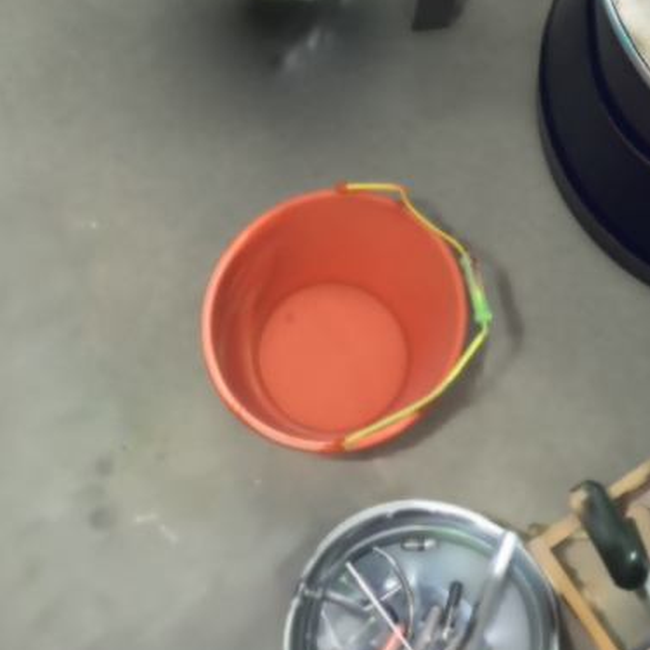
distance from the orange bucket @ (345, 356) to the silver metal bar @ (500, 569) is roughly 0.4m
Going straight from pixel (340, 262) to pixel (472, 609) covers 0.5m.
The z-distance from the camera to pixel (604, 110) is 1.8m.
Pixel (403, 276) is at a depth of 1.9m.
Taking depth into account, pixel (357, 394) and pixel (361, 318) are 0.1m apart.
